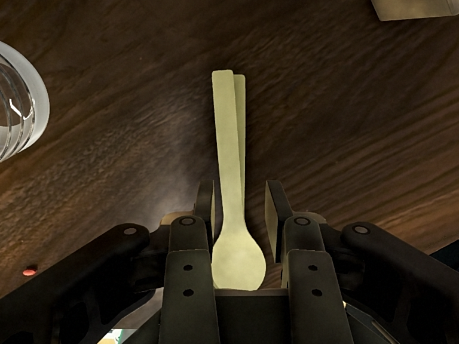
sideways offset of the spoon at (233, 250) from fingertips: left 2 millimetres
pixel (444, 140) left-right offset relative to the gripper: right 124 millimetres
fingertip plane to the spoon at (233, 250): 42 millimetres
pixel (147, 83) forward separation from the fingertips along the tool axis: 45 millimetres
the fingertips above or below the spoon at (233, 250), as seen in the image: above
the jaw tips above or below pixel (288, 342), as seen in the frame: above
